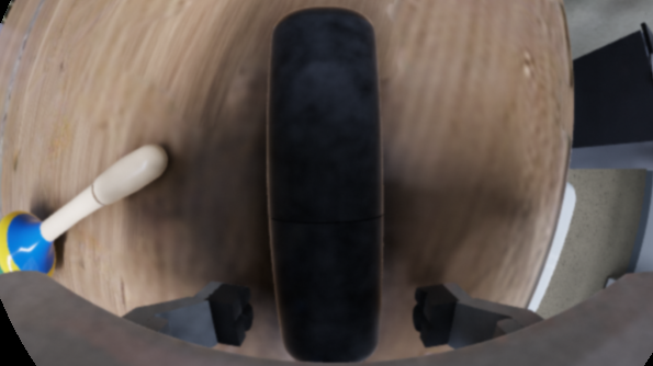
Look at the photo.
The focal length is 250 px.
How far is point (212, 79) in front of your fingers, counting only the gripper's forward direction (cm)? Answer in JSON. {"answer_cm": 0.9}
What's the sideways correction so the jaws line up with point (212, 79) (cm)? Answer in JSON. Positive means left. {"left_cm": 5.1}
